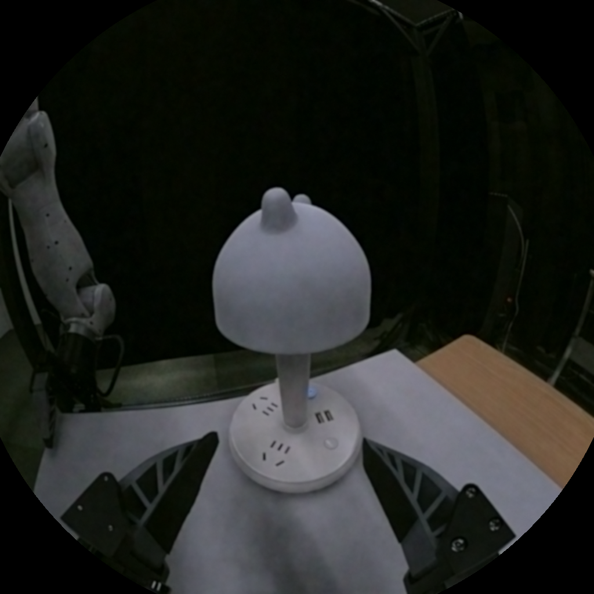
Are my finger tips less than 20 centimeters off from the spot at pixel (390, 415)?
A. No
B. Yes
B
What's the distance between the gripper's fingertips and the spot at pixel (334, 385)?
A. 17 centimeters
B. 35 centimeters
A
How much approach distance remains between the fingertips and the spot at pixel (464, 376)?
A. 17 centimeters
B. 9 centimeters
C. 32 centimeters
D. 4 centimeters
A
How far to the side of the end effector does the spot at pixel (464, 376) lie?
A. left 27 centimeters
B. right 27 centimeters
B
